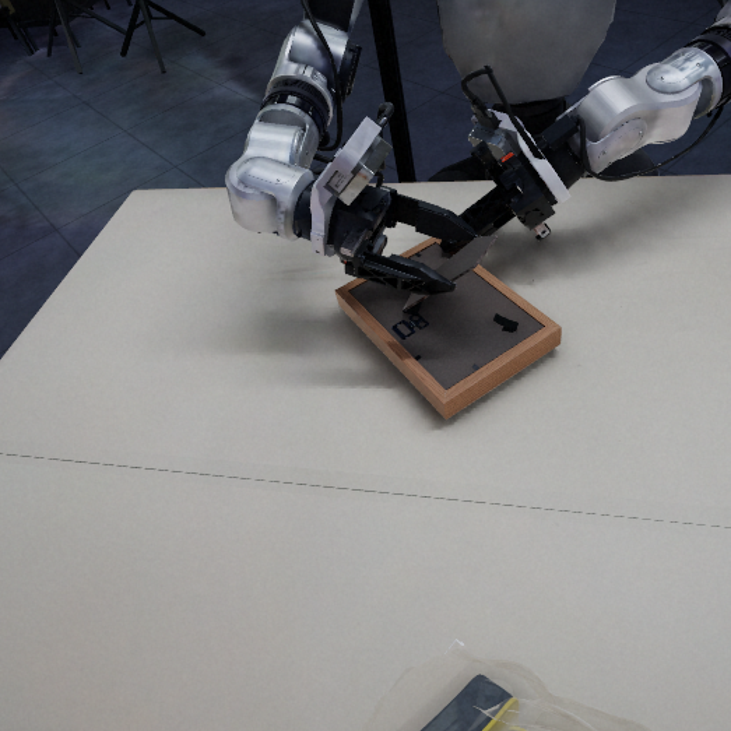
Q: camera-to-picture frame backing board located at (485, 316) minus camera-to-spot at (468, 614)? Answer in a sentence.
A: From the viewpoint, the picture frame backing board located at (485, 316) is farther than the spot at (468, 614) by approximately 124 mm.
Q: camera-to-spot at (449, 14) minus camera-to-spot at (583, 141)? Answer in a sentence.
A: From the viewpoint, the spot at (449, 14) is farther than the spot at (583, 141) by approximately 156 mm.
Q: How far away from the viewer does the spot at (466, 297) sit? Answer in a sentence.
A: In this image, the depth of the spot at (466, 297) is roughly 534 mm.
